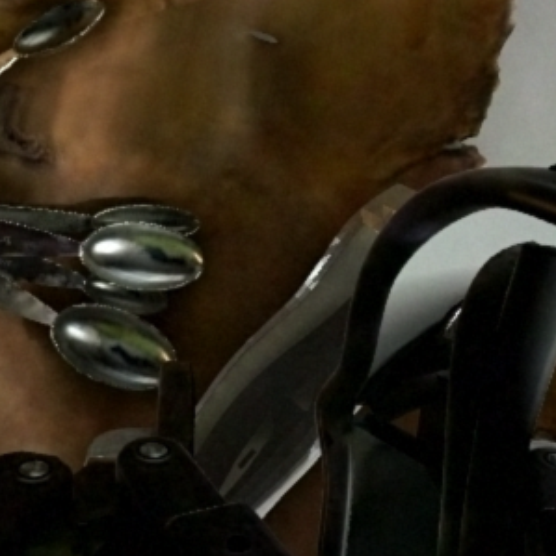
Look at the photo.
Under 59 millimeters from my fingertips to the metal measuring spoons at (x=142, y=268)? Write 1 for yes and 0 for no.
0
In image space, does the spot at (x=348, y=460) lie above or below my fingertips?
below
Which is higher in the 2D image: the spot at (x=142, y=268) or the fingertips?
the spot at (x=142, y=268)
